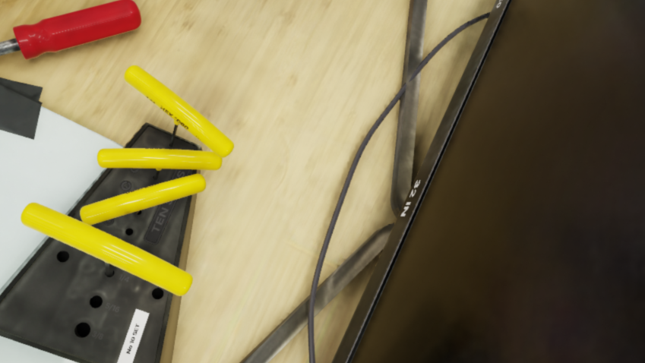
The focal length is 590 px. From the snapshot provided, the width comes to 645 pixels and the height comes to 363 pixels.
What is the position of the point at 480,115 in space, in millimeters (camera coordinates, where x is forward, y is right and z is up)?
(473, 125, 52)

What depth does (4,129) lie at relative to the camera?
476 millimetres

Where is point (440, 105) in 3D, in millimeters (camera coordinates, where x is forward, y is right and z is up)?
(603, 119, 77)

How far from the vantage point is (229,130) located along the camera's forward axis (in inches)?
21.06

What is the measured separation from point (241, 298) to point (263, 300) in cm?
1.9

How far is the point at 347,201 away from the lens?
55.4cm

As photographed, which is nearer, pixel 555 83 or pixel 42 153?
pixel 555 83

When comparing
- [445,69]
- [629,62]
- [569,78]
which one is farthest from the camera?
[445,69]

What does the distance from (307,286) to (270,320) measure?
0.044 meters

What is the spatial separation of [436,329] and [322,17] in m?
0.338

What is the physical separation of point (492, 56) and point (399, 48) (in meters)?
0.118

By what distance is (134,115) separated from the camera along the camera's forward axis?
0.514 metres

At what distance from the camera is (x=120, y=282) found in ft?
1.463

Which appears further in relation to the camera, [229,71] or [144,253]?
[229,71]

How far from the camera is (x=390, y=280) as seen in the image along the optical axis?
17.65 inches

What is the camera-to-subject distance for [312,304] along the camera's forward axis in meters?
0.497

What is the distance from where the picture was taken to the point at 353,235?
54.9 centimetres
